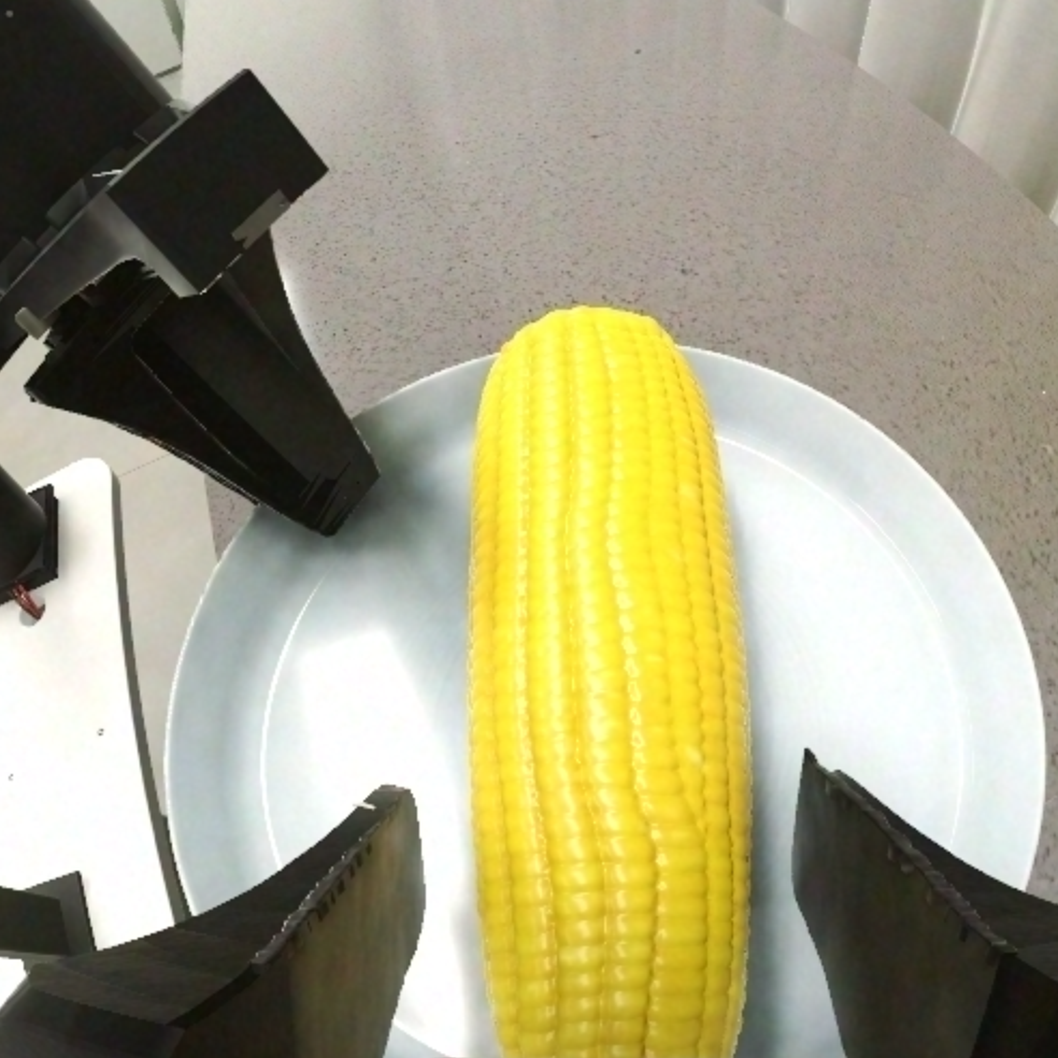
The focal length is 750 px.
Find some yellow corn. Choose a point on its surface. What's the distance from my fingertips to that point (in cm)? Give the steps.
Where the fingertips would meet: pixel (608, 824), depth ~ 11.3 cm
Yellow corn: pixel (590, 527), depth ~ 10.9 cm
Forward = object depth - fingertip depth = 10.9 - 11.3 = -0.4 cm
Right of the fingertips ~ -0.3 cm
Down from the fingertips ~ -4.5 cm
Distance = sqrt(forward**2 + right**2 + down**2) = sqrt((-0.4)**2 + (-0.3)**2 + (-4.5)**2) = 4.5 cm
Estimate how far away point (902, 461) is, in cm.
14.8
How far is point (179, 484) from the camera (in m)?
1.380
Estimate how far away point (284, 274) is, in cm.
40.0
